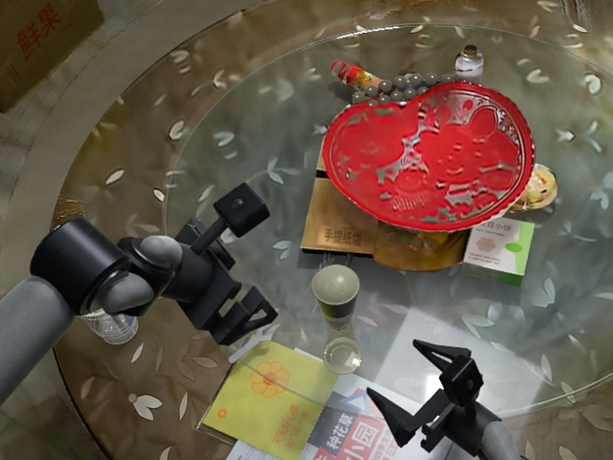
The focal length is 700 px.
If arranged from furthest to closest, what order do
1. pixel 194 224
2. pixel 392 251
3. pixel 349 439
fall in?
pixel 392 251 > pixel 349 439 > pixel 194 224

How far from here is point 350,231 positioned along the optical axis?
44.22 inches

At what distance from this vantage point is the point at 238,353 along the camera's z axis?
3.329 feet

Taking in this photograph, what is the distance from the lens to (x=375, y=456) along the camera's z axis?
0.928 metres

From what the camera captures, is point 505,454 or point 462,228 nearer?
point 505,454

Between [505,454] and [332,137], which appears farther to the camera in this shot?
[332,137]

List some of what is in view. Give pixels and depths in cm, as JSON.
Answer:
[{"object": "green white box", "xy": [489, 244], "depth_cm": 106.3}, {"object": "red disc", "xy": [483, 136], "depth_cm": 110.8}]

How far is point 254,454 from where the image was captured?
3.092ft

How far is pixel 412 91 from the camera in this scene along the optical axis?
3.955 feet

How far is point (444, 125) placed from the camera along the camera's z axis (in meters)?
1.138

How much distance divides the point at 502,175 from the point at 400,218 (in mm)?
171

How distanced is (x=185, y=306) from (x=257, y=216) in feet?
0.398

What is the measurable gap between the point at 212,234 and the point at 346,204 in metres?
0.500

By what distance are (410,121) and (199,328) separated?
615mm

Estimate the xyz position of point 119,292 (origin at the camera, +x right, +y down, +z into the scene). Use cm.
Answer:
(-15.0, 5.0, 55.5)

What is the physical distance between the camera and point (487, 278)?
3.467 feet

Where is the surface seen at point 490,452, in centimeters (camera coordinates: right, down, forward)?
(20.7, 25.0, 78.5)

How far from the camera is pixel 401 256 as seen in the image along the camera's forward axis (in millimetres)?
1082
